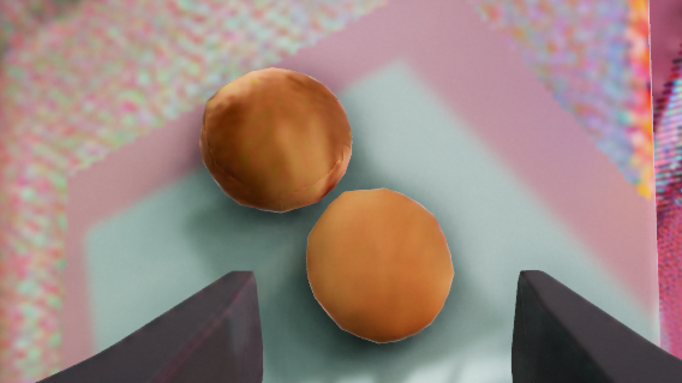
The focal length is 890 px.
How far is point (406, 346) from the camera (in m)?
0.131
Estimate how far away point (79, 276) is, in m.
0.133
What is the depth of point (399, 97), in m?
0.135
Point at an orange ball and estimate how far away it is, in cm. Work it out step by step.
Pixel: (384, 235)
Edges: (313, 227), (444, 302)
Apparent span = √((444 - 313)² + (302 - 227)²) = 151 px
True span ≈ 2.1 cm
Distance = focal length × true span / apparent span = 890 × 2.1 / 151 = 12.4 cm
